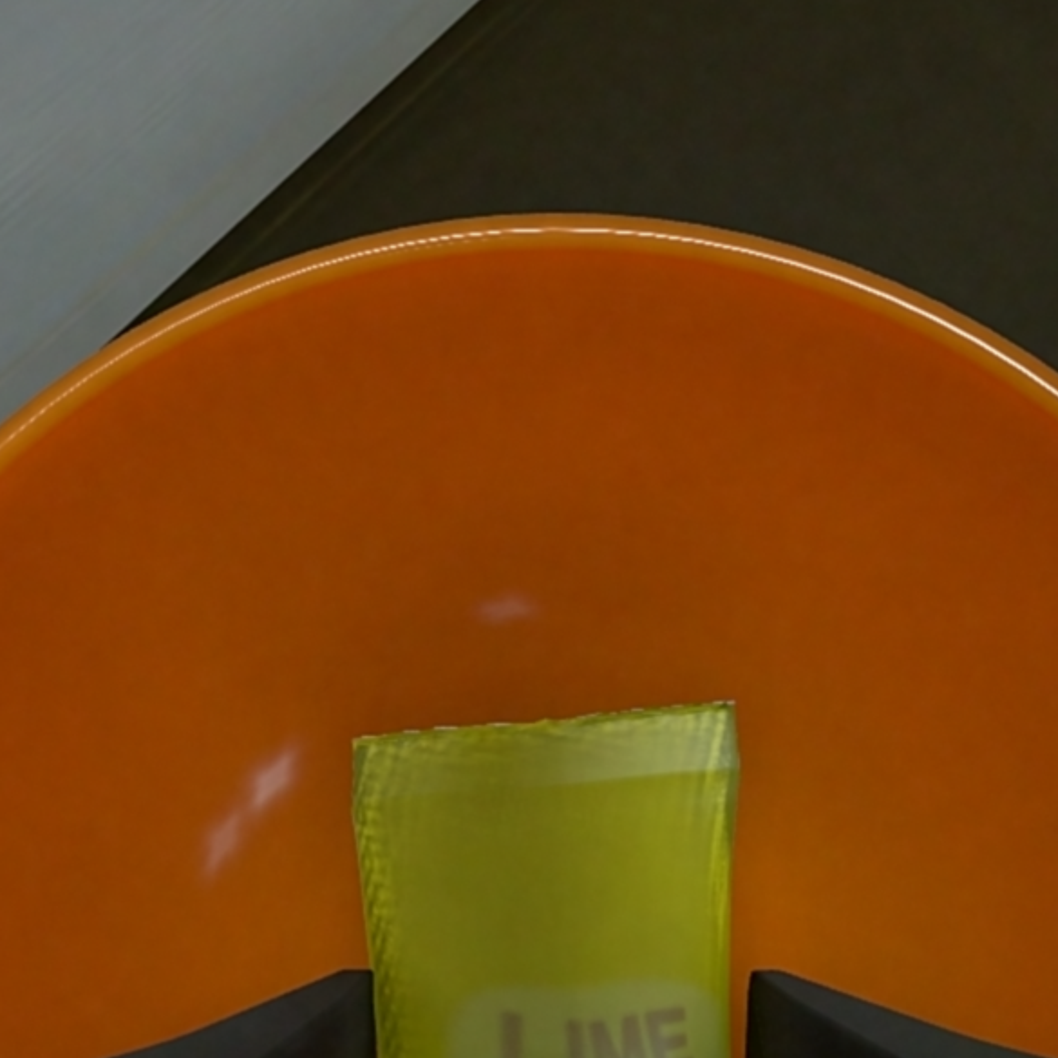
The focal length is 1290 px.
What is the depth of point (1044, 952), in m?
0.117
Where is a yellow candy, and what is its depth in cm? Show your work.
Position in the image: (604, 825)
Endpoints: (376, 1022), (728, 1002)
Size in pixels = sqrt((728 - 376)**2 + (1022 - 1002)**2) = 353 px
True size ~ 2.8 cm
Depth = focal length * true size / size in pixels = 1290 * 2.8 / 353 = 10.2 cm
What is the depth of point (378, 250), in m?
0.099
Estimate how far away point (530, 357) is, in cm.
11.3
